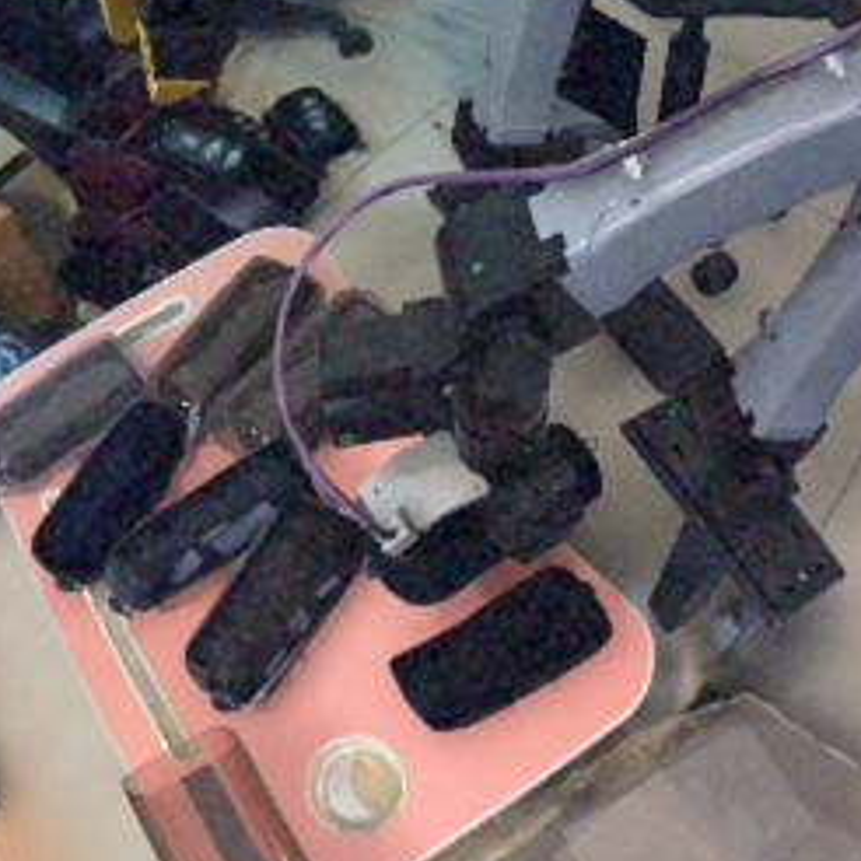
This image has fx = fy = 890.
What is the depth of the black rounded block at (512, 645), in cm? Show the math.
Physical span: about 15.3 cm
Edge pixels: (409, 709), (594, 595)
Apparent span = sqrt((594 - 409)^2 + (709 - 595)^2) = 217 px
Depth = focal length * physical span / apparent span = 890 * 15.3 / 217 = 62.8 cm
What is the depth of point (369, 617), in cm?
68.2
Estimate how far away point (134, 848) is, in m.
0.853
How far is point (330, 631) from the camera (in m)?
0.678
